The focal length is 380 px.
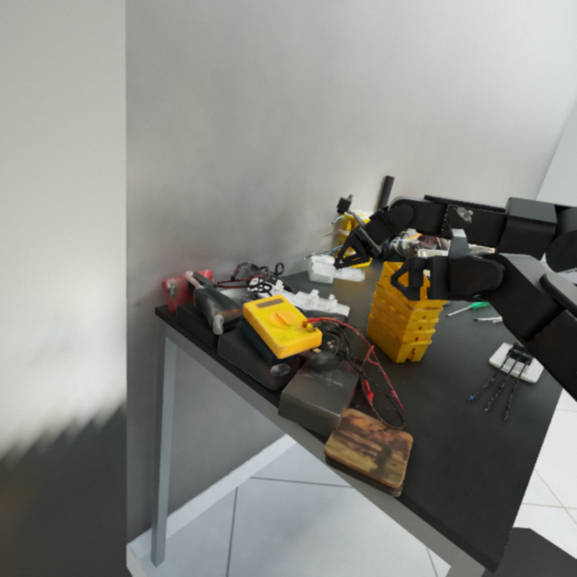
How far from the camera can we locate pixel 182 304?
669mm

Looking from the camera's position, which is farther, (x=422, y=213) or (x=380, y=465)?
(x=422, y=213)

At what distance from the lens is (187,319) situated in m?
0.643

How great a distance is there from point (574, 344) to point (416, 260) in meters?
0.223

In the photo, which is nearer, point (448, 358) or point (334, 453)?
point (334, 453)

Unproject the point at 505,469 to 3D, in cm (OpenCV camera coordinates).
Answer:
(26.9, 22.4, 46.9)

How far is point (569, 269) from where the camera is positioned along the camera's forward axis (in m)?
0.684

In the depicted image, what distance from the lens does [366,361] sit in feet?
2.125

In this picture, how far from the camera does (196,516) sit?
1.099 meters

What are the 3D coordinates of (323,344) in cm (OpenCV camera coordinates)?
(5.0, 8.1, 54.3)

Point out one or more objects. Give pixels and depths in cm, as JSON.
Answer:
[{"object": "yellow multimeter", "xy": [269, 323], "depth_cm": 54.3}, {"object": "dark grey carton", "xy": [324, 390], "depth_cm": 49.4}, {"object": "printed coasters", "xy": [364, 434], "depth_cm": 46.4}]

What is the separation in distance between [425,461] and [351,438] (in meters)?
0.097

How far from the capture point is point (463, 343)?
777 mm

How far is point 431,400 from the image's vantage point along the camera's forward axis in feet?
1.888

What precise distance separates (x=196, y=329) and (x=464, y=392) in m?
0.450

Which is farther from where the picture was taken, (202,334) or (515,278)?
(202,334)

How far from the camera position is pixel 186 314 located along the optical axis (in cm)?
64.4

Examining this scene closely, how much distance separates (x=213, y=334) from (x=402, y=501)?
0.345 m
